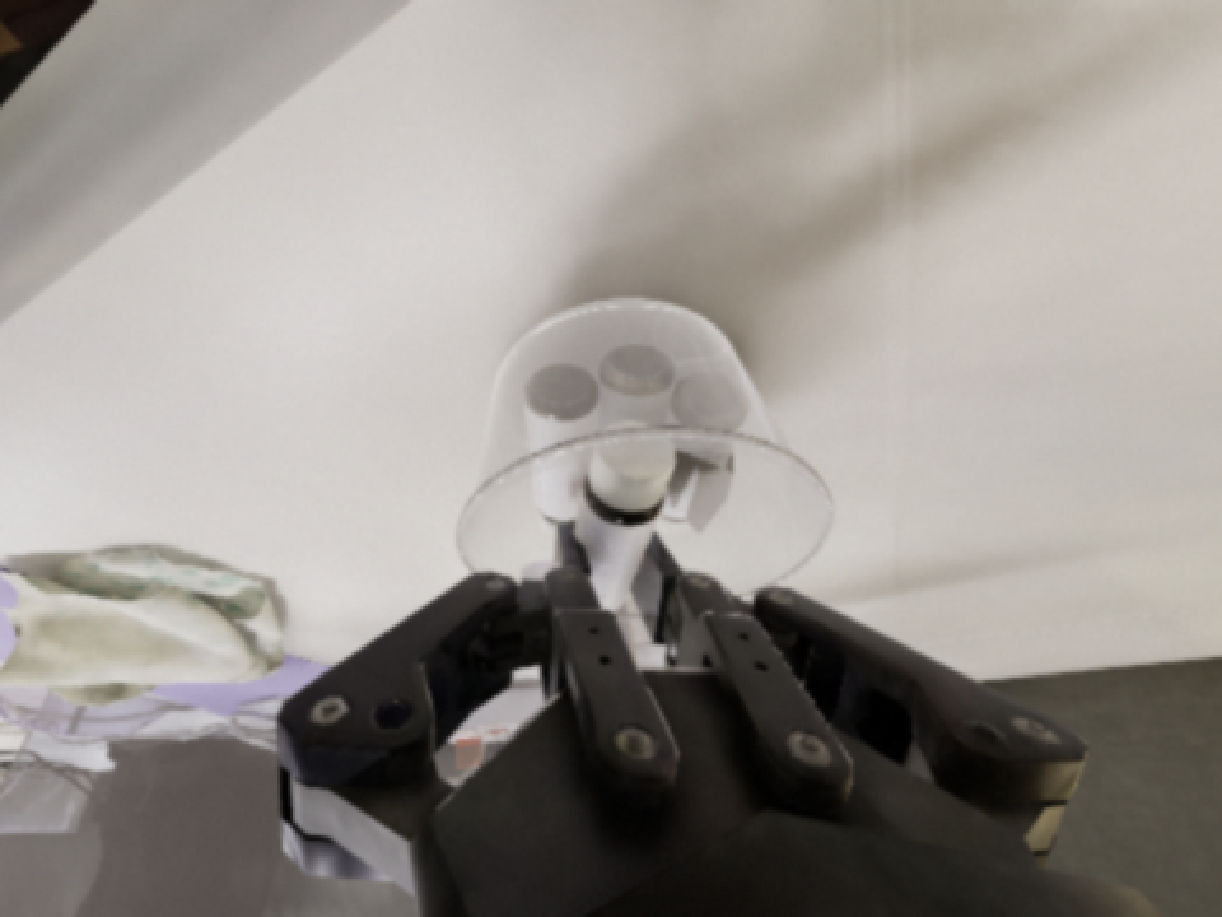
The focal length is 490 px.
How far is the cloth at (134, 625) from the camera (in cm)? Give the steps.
Physical size ≈ 18.7 cm
Opposite edges: (18, 640), (272, 608)
Apparent size = √((272 - 18)² + (640 - 608)²) = 256 px
Distance = focal length · physical size / apparent size = 490 · 18.7 / 256 = 35.8 cm
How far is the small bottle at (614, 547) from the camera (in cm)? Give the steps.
Physical size ≈ 2.1 cm
Opposite edges: (575, 537), (643, 555)
Apparent size = √((643 - 575)² + (555 - 537)²) = 70 px
Distance = focal length · physical size / apparent size = 490 · 2.1 / 70 = 14.7 cm
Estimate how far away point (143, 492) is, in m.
0.261
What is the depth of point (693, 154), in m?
0.134
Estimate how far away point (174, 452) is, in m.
0.234
